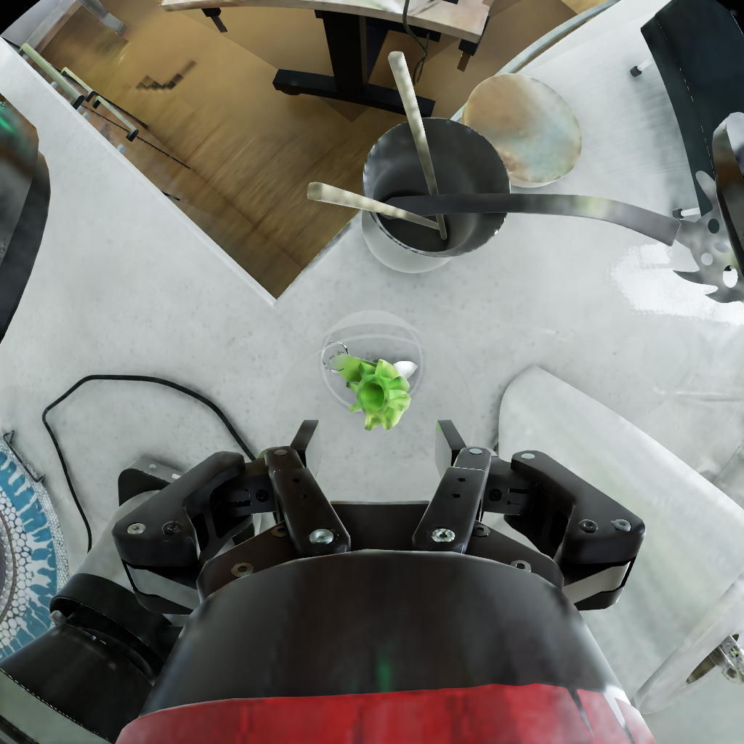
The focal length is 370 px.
Question: How far must the end effector travel sideways and vertically to aim directly at the point at column 551, row 191? Give it in centimetres. Just the number. Use signs: + is right and up.
Answer: 18.1, 18.1

Question: Is the point at column 639, row 472 less than 10 cm from where the fingers end?
Answer: Nope.

Question: I want to know the distance between the gripper fingertips and the point at column 540, row 221. Give it in centimetres. Just the number.
Answer: 29.1

